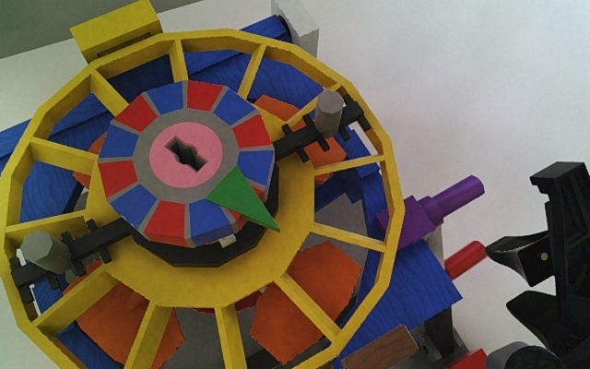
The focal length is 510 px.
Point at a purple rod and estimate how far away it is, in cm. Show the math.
Position in the image: (452, 202)
Edge pixels: (439, 206), (482, 181)
Size in the image = sqrt((482 - 439)^2 + (206 - 181)^2) = 50 px
Actual size: about 3.6 cm
Distance = focal length * actual size / size in the image = 510 * 3.6 / 50 = 36.7 cm
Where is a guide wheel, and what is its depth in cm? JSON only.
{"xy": [142, 278], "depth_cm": 26.9}
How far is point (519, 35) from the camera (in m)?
0.620
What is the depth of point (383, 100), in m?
0.581
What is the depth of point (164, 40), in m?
0.326
